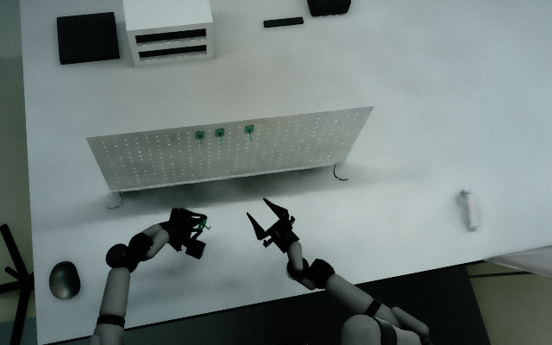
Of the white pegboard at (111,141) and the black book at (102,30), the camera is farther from the black book.
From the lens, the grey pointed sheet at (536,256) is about 1.7 metres away.
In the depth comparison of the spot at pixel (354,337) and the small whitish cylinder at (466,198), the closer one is the spot at pixel (354,337).
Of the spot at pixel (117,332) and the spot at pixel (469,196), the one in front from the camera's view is the spot at pixel (117,332).
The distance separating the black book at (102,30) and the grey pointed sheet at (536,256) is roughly 1.5 metres.
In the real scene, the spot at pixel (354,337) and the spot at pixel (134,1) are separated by 1.2 metres, point to point.
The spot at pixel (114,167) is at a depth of 1.6 metres.
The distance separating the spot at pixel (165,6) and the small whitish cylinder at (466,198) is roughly 1.1 metres.
